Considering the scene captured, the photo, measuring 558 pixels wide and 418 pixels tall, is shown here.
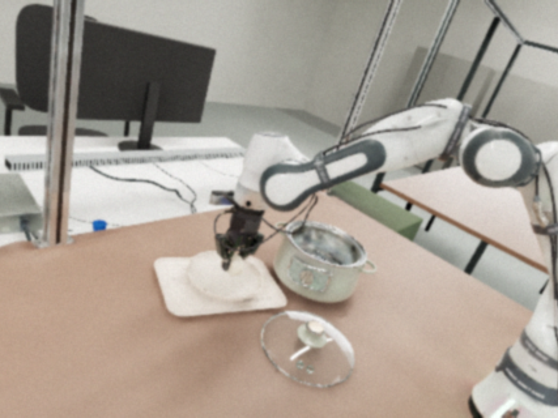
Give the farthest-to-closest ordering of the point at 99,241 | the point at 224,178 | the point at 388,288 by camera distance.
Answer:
1. the point at 224,178
2. the point at 388,288
3. the point at 99,241

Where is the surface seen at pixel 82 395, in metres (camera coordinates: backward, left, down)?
(-0.662, 0.322, 0.307)

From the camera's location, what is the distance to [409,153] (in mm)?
748

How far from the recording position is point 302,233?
119.5 centimetres

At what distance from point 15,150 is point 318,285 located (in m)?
1.163

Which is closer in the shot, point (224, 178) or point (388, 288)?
point (388, 288)

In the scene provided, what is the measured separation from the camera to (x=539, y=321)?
30.74 inches

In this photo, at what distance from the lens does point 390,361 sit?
0.950 m

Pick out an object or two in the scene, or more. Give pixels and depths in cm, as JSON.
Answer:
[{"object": "pale green pot", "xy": [319, 277], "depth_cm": 101.4}, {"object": "clear glass pot lid", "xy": [295, 340], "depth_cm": 87.6}]

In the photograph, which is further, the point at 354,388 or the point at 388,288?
the point at 388,288

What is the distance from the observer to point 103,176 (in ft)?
4.676

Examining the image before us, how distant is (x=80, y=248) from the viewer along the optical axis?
0.991 meters

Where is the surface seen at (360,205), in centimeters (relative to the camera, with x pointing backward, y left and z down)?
(-205.9, -42.6, -1.7)

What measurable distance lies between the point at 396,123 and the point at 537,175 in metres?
0.261

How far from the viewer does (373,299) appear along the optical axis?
117.2 cm

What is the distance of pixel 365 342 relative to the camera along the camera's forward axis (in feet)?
3.229

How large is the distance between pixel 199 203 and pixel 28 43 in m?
1.472

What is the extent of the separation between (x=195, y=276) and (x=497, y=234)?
5.859 feet
